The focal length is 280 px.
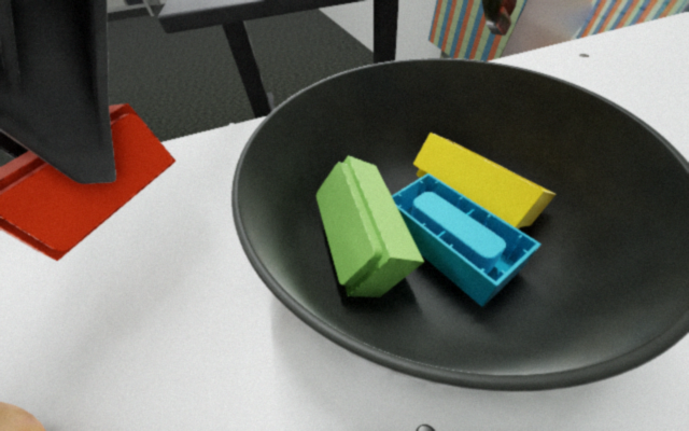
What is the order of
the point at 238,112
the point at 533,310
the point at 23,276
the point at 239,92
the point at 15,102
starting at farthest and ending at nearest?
1. the point at 239,92
2. the point at 238,112
3. the point at 23,276
4. the point at 533,310
5. the point at 15,102

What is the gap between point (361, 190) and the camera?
0.431ft

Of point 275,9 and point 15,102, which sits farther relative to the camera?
point 275,9

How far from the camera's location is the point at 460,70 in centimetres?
16.2

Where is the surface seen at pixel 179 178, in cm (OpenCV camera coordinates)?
(-12.7, -2.8, 21.6)

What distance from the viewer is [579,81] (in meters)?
0.258

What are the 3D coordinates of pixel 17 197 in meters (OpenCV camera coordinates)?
(-0.110, -0.006, 0.095)

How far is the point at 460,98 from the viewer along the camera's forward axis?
17.1 centimetres

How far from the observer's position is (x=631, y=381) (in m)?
0.114

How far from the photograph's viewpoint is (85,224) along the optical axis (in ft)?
0.366

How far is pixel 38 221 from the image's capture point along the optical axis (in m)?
0.100

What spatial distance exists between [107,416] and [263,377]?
67mm

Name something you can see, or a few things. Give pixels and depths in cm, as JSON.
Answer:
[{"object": "green building block", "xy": [373, 253], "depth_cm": 10.9}, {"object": "red building block", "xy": [28, 213], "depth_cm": 9.8}, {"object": "yellow building block", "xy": [484, 188], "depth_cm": 13.6}, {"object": "blue building block", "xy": [433, 207], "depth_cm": 14.0}]

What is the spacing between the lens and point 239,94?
179.4 centimetres

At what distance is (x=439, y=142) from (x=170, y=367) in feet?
0.568

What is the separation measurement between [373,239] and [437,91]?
0.374ft

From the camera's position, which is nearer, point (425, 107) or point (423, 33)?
point (425, 107)
